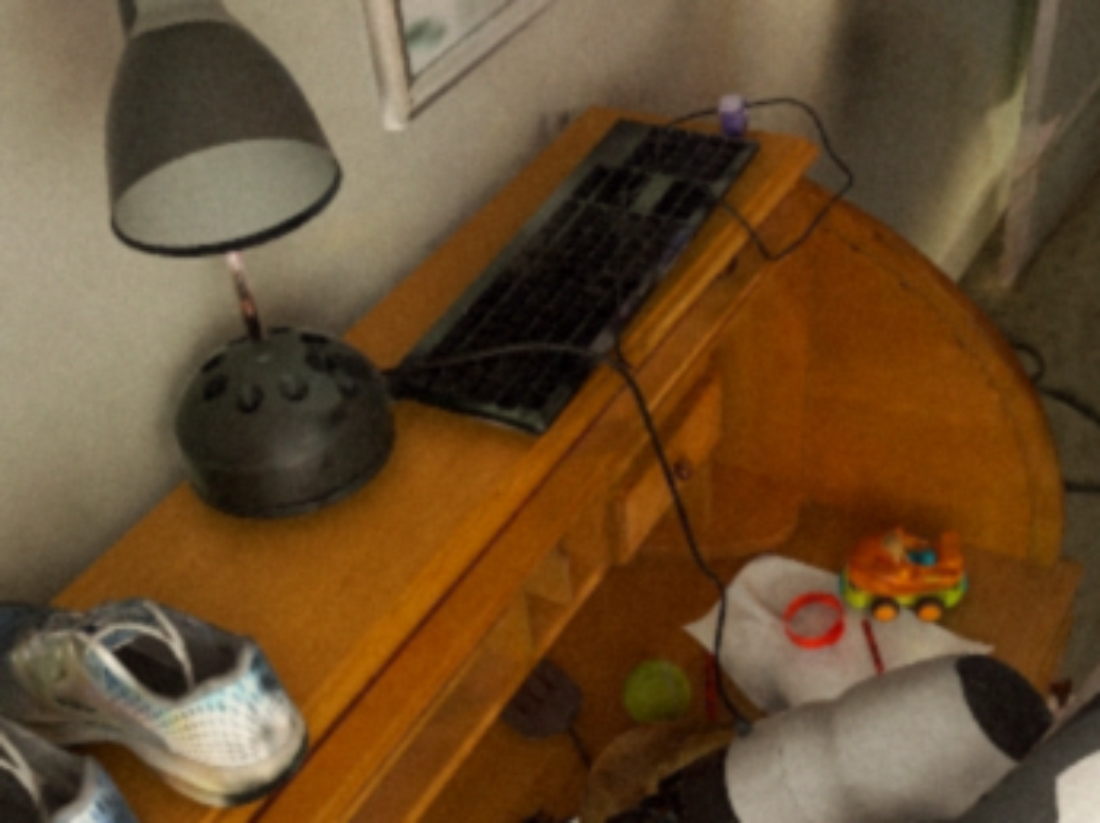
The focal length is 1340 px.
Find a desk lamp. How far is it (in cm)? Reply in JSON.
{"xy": [246, 135], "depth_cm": 62.3}
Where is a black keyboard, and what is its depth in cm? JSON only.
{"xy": [519, 300], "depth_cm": 110.1}
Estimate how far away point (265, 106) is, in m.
0.63
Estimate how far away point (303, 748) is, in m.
0.81
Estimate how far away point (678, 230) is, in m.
1.16
